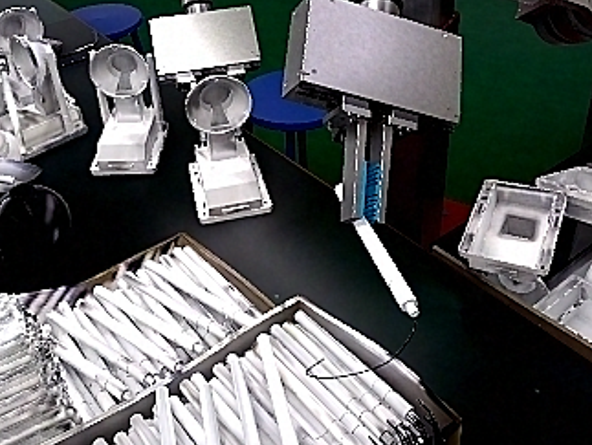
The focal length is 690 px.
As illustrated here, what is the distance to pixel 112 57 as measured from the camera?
1.002m

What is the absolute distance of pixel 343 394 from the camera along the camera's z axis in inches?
22.80

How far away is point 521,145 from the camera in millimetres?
2368

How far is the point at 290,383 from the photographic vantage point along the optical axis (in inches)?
23.07

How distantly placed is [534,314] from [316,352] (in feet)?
0.940

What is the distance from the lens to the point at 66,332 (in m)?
0.683

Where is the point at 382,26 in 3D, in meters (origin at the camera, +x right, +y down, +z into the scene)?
(0.072, -0.164, 0.565)

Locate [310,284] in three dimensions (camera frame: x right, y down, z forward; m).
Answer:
(0.016, 0.067, 0.821)

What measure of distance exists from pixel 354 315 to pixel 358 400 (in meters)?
0.209

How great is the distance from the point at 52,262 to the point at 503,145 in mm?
1839

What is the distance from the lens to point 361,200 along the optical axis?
542 mm

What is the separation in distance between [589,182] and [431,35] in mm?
452

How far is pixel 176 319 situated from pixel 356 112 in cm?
29.4

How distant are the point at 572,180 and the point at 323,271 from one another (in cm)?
37.0

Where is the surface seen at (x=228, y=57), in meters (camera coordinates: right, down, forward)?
(-0.093, -0.229, 0.932)

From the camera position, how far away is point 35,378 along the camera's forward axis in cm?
56.3

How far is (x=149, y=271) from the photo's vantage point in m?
0.748

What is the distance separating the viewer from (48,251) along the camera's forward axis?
0.875 metres
